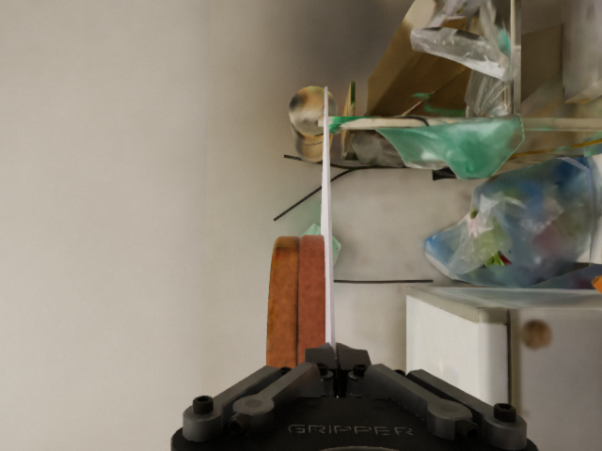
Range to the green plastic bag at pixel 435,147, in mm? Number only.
915
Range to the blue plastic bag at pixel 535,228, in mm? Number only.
984
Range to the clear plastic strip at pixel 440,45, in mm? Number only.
951
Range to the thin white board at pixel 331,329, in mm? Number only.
207
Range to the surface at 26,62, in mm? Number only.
1343
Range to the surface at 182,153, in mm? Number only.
1318
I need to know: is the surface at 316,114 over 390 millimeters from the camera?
yes
